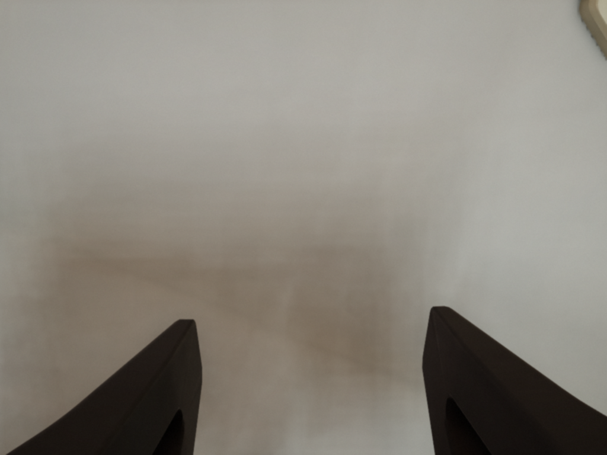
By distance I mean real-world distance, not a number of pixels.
I want to know how far the point at x=157, y=337 is from the point at x=465, y=323. Answer: 0.047 m
Is the point at x=170, y=410 more than 0.03 m from where the picture was taken? (Y/N) Answer: Y
which one is more distant the point at x=604, y=34 or the point at x=465, y=323 Answer: The point at x=604, y=34
What's the depth to the point at x=472, y=454? Answer: 0.075 m
